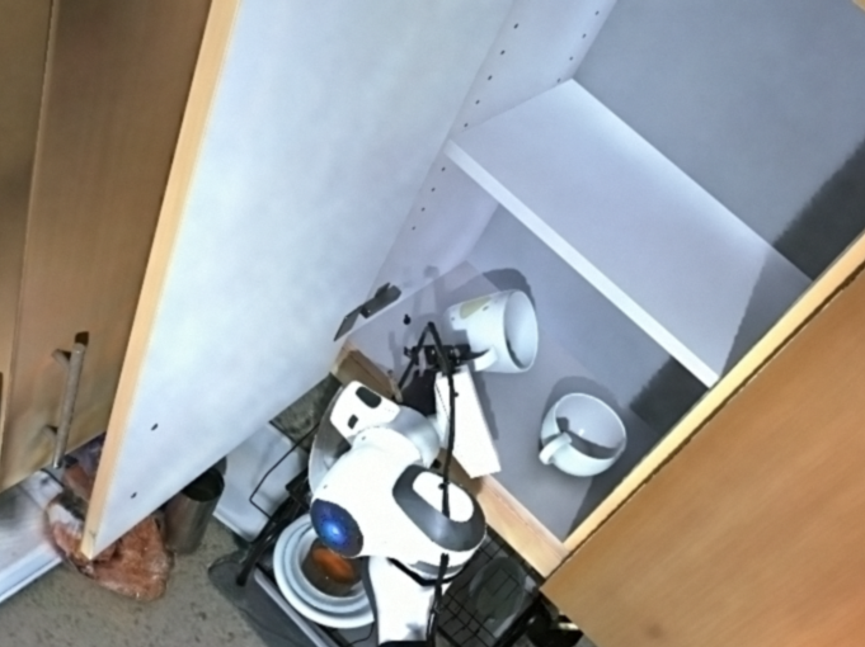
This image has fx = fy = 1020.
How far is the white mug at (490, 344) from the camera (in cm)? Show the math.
Physical size ≈ 9.8 cm
Edges: (482, 297), (495, 371)
Apparent size = sqrt((495 - 482)^2 + (371 - 297)^2) = 75 px
Depth = focal length * physical size / apparent size = 1020 * 9.8 / 75 = 133.3 cm
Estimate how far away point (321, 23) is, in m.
0.692
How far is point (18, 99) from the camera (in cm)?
70.8
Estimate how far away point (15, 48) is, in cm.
67.3
